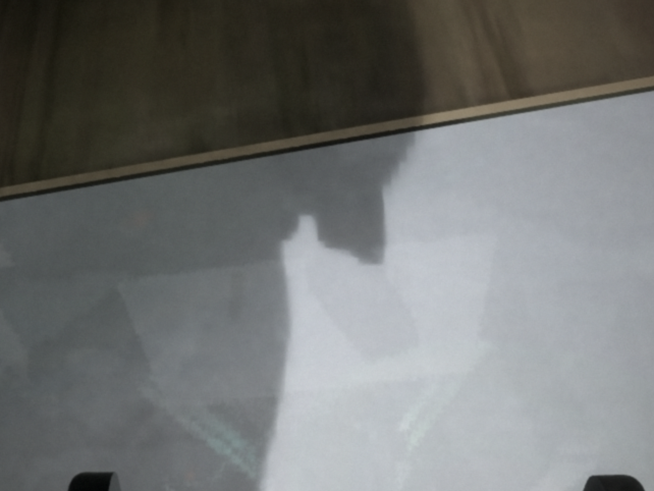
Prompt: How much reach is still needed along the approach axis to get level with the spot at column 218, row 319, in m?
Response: 0.17 meters.

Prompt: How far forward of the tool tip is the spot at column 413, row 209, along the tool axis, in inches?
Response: 9 inches.

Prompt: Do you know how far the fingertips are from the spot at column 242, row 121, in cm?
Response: 30 centimeters.

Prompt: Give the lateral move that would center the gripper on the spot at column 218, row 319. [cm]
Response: 3 centimeters to the left.

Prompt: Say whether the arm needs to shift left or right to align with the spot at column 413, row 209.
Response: Right.

